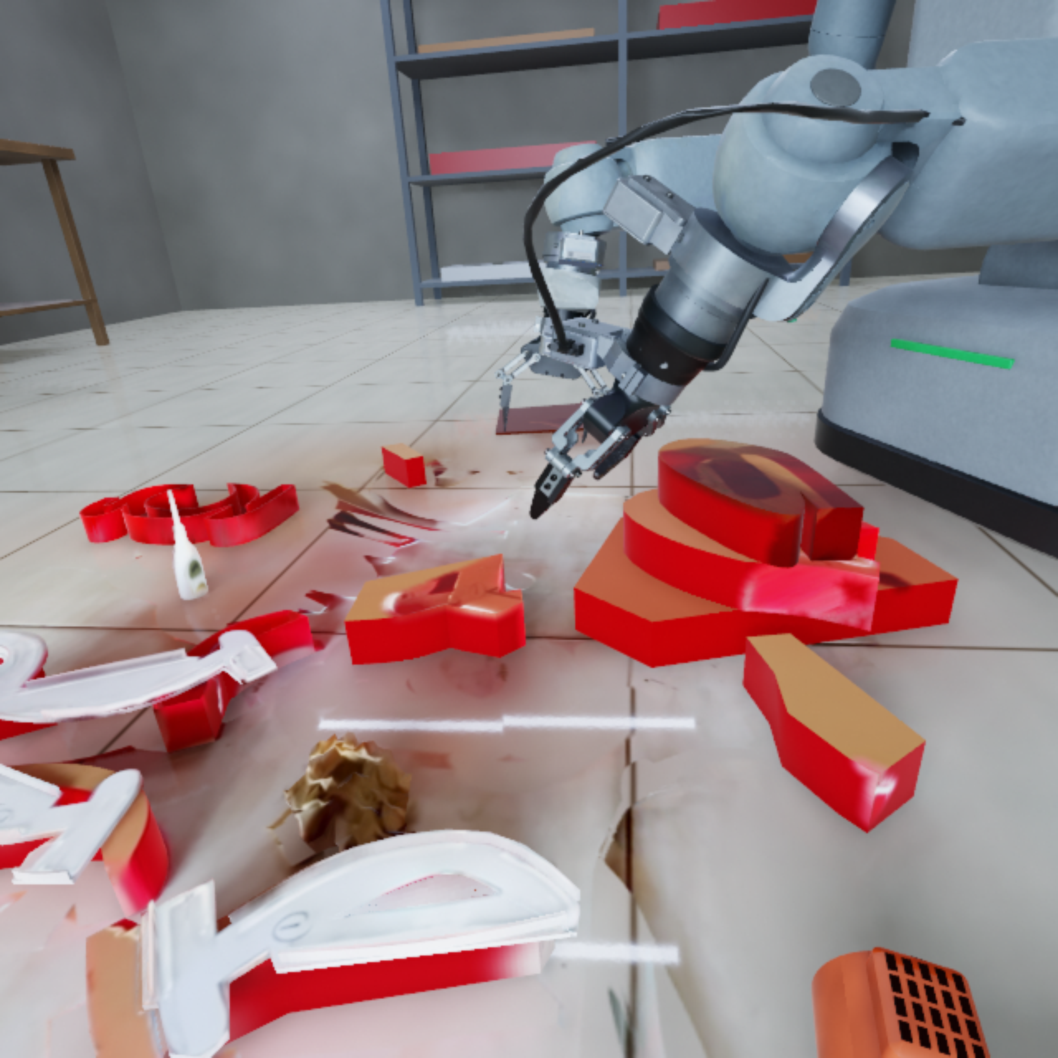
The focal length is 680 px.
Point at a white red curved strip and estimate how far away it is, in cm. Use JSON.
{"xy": [85, 700], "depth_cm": 52.1}
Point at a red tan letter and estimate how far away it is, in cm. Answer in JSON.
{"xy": [412, 619], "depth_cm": 61.0}
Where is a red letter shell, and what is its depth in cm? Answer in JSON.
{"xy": [243, 523], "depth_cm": 88.6}
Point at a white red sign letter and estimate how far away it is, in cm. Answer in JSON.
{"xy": [286, 919], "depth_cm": 33.7}
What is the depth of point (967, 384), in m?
0.690
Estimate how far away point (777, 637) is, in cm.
54.2
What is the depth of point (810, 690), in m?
0.479
